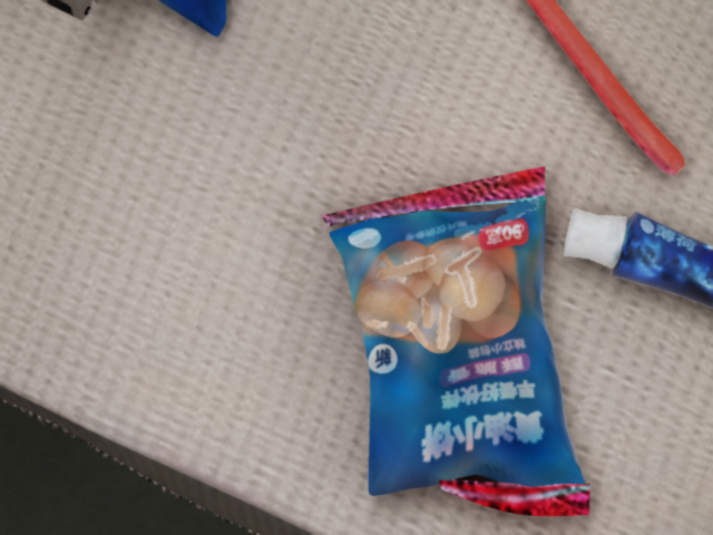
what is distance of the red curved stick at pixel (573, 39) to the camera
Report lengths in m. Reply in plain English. Maybe 1.26 metres.
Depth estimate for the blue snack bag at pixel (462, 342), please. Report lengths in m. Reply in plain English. Looks like 1.22 metres.
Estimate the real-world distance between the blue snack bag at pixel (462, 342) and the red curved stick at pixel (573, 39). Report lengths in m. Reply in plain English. ~0.19 metres
